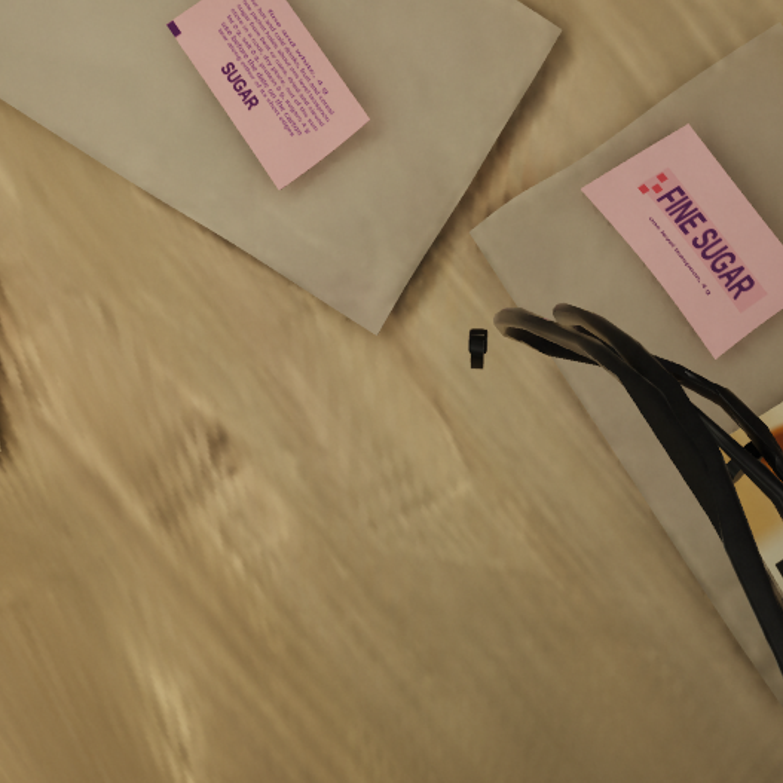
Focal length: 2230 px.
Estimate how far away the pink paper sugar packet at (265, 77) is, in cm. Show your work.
Physical span ~ 3.4 cm
Edge pixels: (223, 107), (316, 42)
Span in the image = sqrt((316 - 223)**2 + (107 - 42)**2) = 113 px
Distance from the camera = focal length * physical span / span in the image = 2230 * 3.4 / 113 = 67.1 cm
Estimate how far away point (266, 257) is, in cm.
67.4
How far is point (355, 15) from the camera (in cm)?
66.9
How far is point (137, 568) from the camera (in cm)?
68.9
